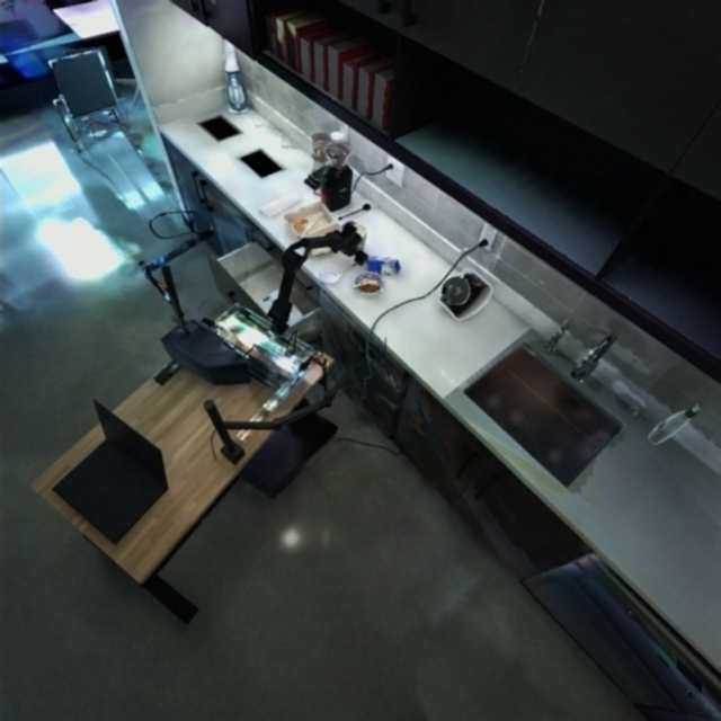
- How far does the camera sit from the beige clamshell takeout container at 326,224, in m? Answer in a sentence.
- In this image, the depth of the beige clamshell takeout container at 326,224 is roughly 2.35 m.
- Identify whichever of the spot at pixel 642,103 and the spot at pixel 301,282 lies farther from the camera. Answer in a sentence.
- Of the spot at pixel 642,103 and the spot at pixel 301,282, the camera is farther from the spot at pixel 301,282.
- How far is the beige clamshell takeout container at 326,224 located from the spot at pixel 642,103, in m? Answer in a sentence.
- In the real scene, the beige clamshell takeout container at 326,224 and the spot at pixel 642,103 are separated by 1.61 m, point to point.
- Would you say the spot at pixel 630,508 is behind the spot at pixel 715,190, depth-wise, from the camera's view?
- Yes.
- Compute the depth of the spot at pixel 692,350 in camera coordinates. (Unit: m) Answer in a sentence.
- Along the camera's viewing axis, the spot at pixel 692,350 is 1.16 m out.
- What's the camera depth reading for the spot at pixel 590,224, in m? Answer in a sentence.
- The camera depth at the spot at pixel 590,224 is 1.42 m.
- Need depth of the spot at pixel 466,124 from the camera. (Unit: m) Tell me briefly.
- The spot at pixel 466,124 sits 1.73 m from the camera.
